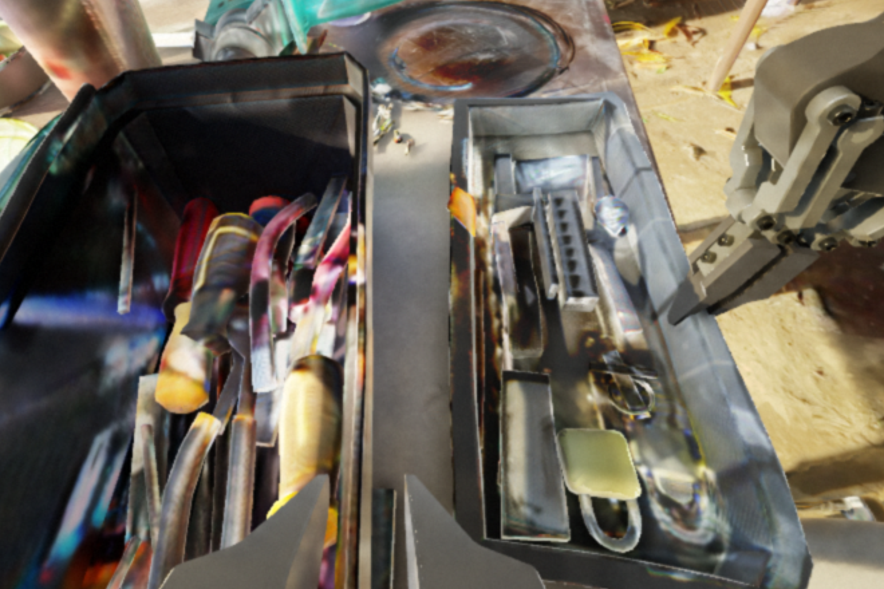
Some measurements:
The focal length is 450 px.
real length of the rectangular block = 0.073 metres
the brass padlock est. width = 0.024 metres
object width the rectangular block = 0.025 metres
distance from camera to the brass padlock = 0.189 metres
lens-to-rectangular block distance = 0.198 metres
